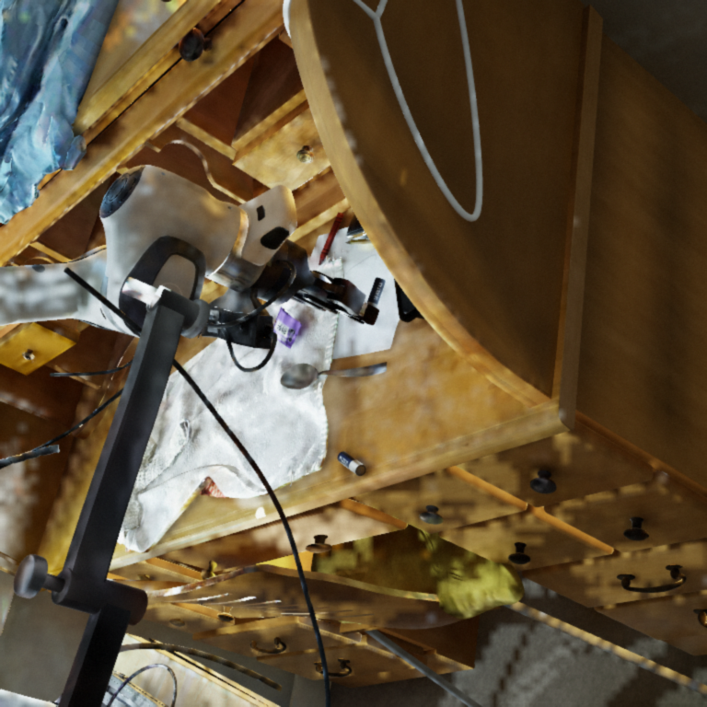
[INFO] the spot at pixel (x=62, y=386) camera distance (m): 2.1
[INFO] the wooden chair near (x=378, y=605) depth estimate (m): 1.5
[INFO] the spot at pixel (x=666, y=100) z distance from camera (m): 1.4
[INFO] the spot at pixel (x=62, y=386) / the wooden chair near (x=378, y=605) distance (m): 0.9
